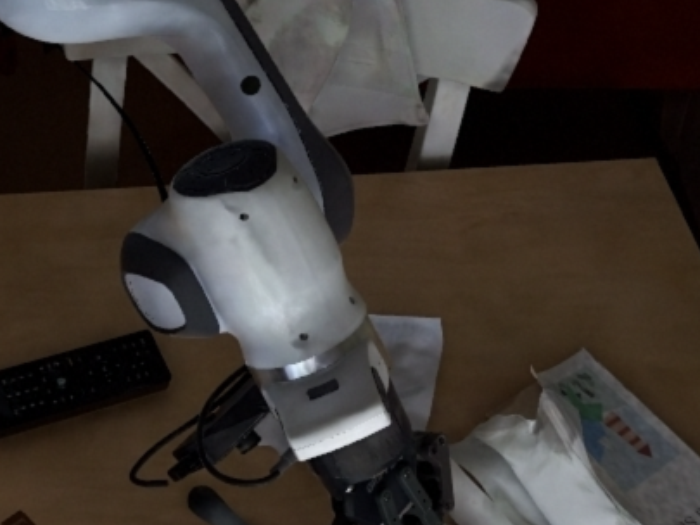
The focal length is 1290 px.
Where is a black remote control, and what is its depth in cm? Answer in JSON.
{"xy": [9, 391], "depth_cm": 103.0}
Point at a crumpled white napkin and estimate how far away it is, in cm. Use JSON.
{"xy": [526, 465], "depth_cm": 100.6}
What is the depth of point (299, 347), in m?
0.810
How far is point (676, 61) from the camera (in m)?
2.026
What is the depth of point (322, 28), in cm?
115.7
